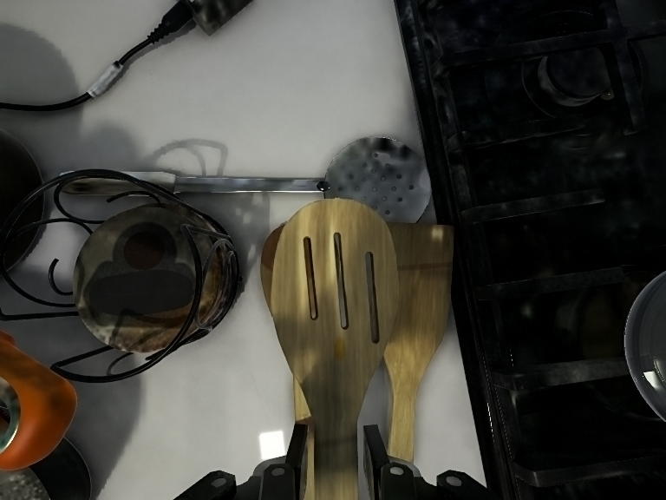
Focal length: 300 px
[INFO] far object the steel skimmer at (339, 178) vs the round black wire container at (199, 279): The steel skimmer
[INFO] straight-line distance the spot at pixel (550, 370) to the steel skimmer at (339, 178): 8 inches
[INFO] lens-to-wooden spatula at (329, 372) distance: 6 inches
